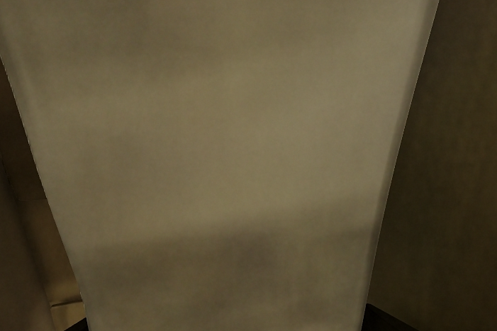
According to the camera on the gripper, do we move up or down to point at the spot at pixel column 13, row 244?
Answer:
Up
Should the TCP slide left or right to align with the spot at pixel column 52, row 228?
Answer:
Left
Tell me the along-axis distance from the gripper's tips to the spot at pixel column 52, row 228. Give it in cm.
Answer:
4.6 cm
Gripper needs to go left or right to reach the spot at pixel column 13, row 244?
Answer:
Left
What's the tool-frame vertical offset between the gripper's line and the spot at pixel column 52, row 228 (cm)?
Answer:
1.4 cm up
